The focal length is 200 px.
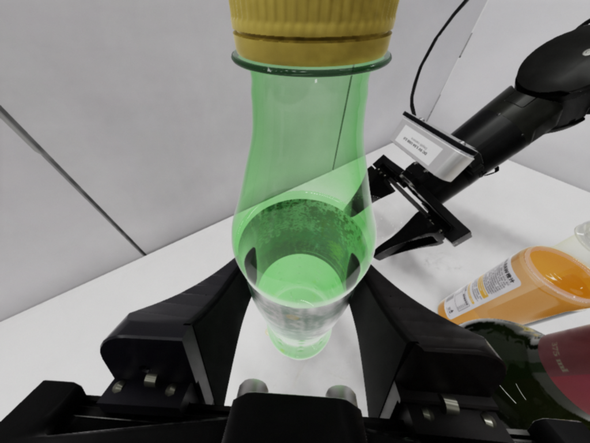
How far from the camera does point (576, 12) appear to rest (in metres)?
0.368

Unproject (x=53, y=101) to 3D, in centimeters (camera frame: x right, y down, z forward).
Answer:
(-20.6, -10.2, 17.2)

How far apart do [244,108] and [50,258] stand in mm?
300

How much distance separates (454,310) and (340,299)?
243mm

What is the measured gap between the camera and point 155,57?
0.191m

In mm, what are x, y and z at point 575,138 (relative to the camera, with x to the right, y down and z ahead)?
(597, -176, 428)

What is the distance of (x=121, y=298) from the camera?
0.275 meters

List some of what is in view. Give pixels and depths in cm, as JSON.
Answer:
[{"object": "green plastic soda bottle", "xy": [307, 146], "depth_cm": 4.4}]

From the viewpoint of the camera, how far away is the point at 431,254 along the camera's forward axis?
327 mm

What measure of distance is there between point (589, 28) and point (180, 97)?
0.368 m

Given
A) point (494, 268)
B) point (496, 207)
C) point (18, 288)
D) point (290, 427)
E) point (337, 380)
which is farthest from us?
point (496, 207)

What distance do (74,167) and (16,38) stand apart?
0.101 m

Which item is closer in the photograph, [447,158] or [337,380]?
[447,158]

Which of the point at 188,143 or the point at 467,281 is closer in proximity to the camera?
the point at 188,143

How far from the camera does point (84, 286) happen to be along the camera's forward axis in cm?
28.5

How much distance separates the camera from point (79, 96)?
0.587 ft

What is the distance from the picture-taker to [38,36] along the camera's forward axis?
14.9 cm

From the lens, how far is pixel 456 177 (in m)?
0.207
